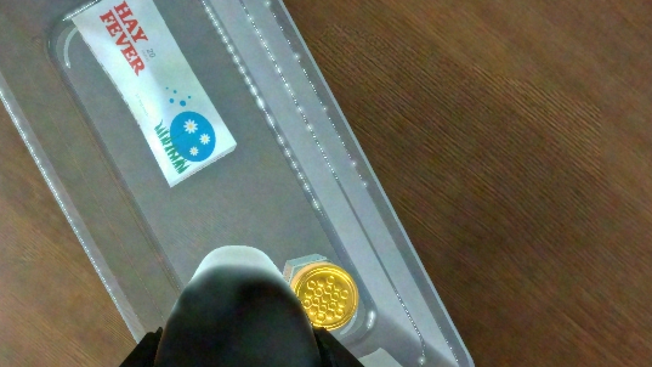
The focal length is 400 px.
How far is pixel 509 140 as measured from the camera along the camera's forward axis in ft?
1.079

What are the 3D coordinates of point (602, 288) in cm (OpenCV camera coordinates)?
(18.0, 7.9, 33.9)

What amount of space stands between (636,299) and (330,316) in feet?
0.772

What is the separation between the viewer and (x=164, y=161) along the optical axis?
23.8 centimetres

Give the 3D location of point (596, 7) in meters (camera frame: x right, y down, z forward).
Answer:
(0.169, -0.115, 0.351)

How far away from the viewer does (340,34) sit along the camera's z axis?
0.302 m

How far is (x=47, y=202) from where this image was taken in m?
0.238

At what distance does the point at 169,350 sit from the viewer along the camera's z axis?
6.5cm

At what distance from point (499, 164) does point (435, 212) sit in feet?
0.181

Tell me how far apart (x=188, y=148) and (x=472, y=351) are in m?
0.245

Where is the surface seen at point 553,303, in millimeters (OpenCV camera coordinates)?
(147, 88, 329)

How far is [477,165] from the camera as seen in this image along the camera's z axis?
1.055 feet

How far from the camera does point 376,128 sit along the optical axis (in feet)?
1.000

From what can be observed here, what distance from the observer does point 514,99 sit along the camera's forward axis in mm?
332

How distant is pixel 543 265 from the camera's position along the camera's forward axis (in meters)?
0.329
